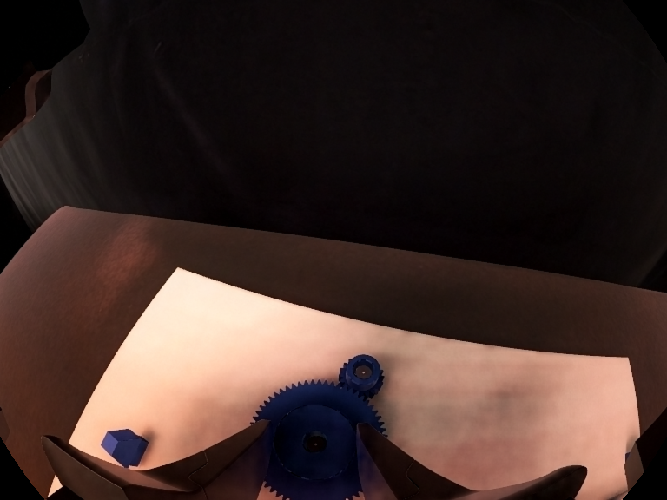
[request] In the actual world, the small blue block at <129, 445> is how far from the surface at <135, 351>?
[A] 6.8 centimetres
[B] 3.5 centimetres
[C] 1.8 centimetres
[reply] A
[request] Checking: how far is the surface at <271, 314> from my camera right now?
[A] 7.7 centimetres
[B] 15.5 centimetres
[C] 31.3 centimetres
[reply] B
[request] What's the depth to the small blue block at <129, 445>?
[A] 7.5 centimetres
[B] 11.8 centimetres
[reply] A
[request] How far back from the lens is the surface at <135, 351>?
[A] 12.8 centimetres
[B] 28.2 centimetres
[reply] A
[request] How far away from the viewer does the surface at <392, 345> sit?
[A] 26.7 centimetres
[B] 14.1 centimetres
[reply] B
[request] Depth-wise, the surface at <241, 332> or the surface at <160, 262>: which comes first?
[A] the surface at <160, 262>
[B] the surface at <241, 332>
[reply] B
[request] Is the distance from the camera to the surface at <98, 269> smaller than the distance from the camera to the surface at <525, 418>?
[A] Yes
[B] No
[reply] B
